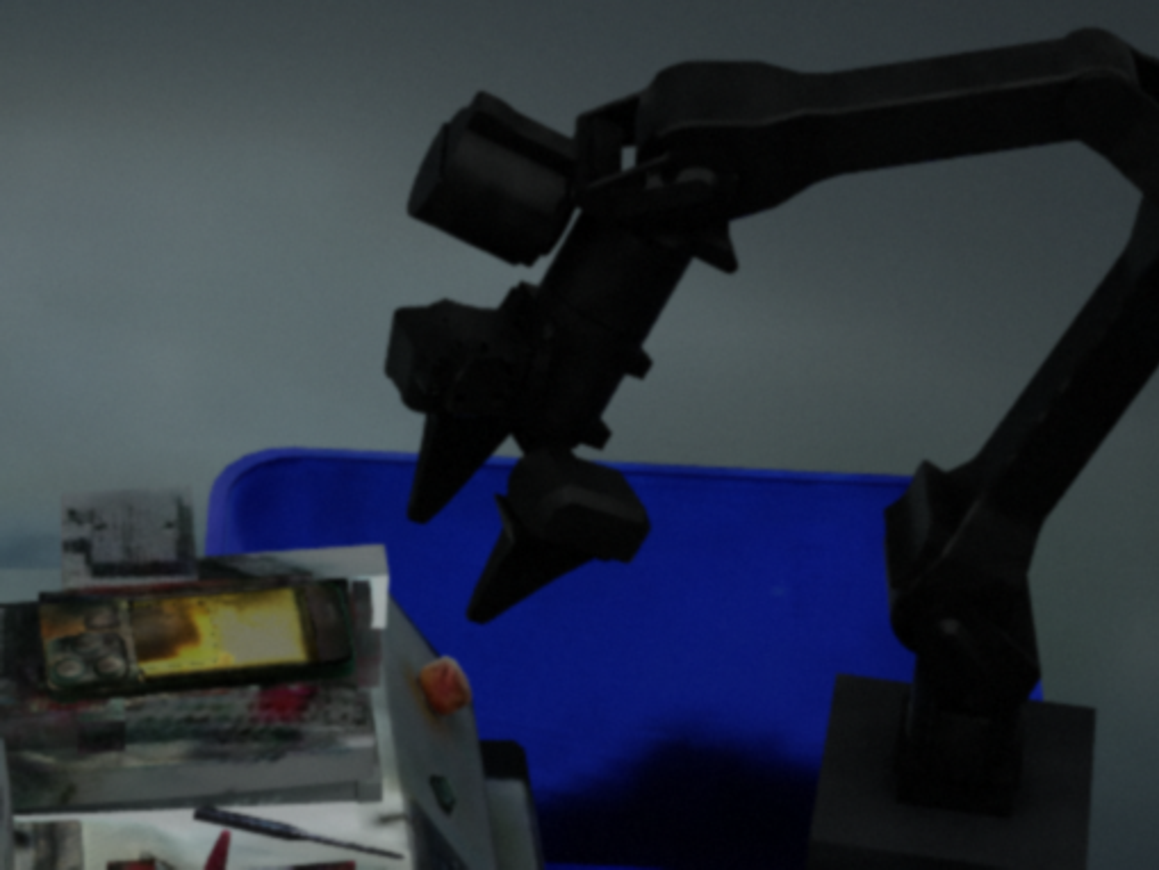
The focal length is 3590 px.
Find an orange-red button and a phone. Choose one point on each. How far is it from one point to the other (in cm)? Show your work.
Orange-red button: at (433, 679), depth ~ 201.8 cm
Phone: at (201, 629), depth ~ 184.8 cm
Offset in the image plane ~ 11.4 cm
Depth offset = 201.8 - 184.8 = 17.0 cm
Distance = sqrt(offset in the image plane**2 + depth offset**2) = sqrt(11.4**2 + 17.0**2) = 20.5 cm
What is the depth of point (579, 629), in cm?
257.1
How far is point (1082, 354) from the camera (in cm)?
170.8
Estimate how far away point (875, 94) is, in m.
1.64
